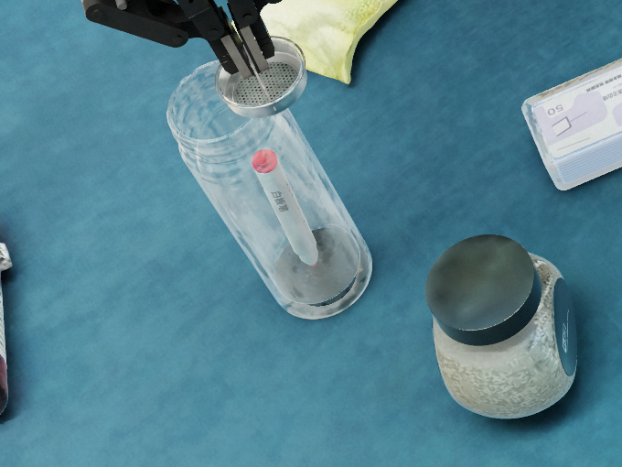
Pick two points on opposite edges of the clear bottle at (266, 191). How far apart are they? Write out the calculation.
Real span ≈ 6.6 cm
Edge pixels: (223, 220), (317, 158)
Apparent span = √((317 - 223)² + (220 - 158)²) = 113 px
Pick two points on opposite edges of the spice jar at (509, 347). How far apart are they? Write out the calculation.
Real span ≈ 9.1 cm
Edge pixels: (447, 389), (572, 306)
Apparent span = √((572 - 447)² + (389 - 306)²) = 150 px
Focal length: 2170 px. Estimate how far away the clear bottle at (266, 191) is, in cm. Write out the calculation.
Distance from the camera = focal length × real span / apparent span = 2170 × 6.6 / 113 = 126.7 cm
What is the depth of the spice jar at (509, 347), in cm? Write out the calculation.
Distance from the camera = focal length × real span / apparent span = 2170 × 9.1 / 150 = 131.6 cm
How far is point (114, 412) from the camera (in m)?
1.36
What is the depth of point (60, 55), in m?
1.54
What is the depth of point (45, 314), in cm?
142.1
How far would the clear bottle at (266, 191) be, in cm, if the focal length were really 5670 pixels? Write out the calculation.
Distance from the camera = focal length × real span / apparent span = 5670 × 6.6 / 113 = 331.2 cm
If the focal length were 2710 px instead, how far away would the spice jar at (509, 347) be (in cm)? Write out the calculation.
Distance from the camera = focal length × real span / apparent span = 2710 × 9.1 / 150 = 164.4 cm
